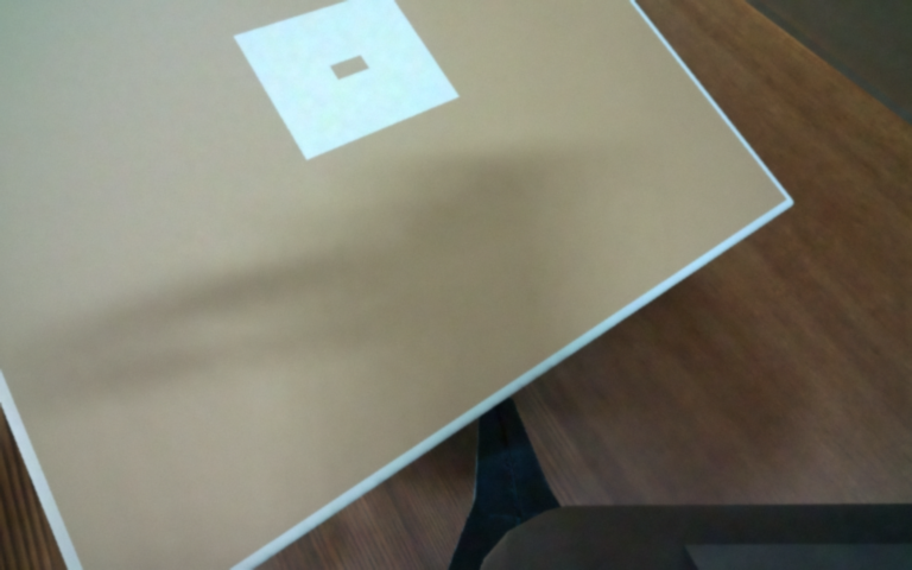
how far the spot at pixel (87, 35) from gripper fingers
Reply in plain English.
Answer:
13.9 cm away.
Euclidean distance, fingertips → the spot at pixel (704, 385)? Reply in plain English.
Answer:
That's about 14.1 cm.
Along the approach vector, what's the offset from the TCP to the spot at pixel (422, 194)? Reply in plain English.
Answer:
That'd be 2.4 cm.
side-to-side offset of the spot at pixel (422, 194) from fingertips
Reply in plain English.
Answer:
Close to 2.0 cm left.
